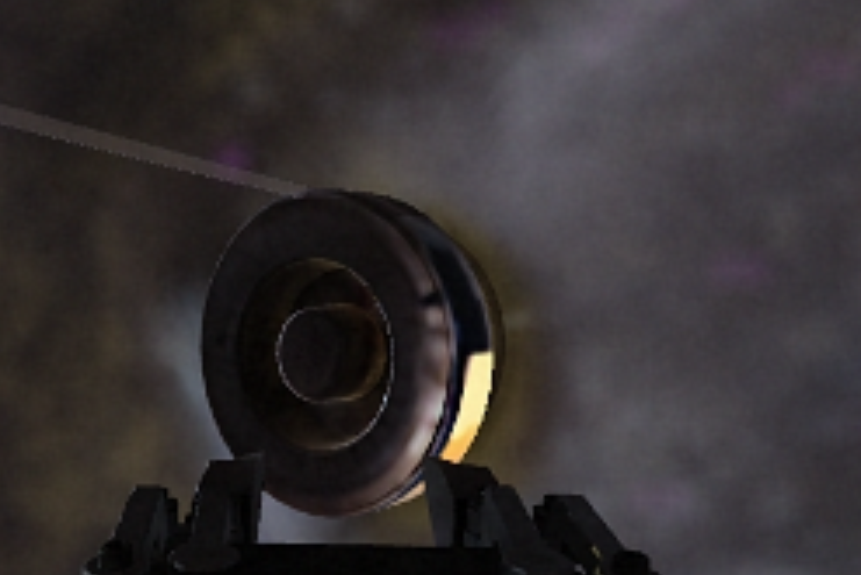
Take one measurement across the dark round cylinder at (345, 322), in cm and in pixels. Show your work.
Real size ≈ 13.5 cm
Endpoints: (345, 192), (345, 514)
Size in the image = 514 - 192 = 322 px
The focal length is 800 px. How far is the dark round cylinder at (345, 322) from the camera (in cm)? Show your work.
Distance from the camera = focal length × real size / size in the image = 800 × 13.5 / 322 = 33.5 cm
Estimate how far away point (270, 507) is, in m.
0.410
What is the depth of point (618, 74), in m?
0.281
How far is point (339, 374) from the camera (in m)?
0.338
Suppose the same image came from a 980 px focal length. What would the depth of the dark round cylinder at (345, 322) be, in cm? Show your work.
Distance from the camera = focal length × real size / size in the image = 980 × 13.5 / 322 = 41.1 cm
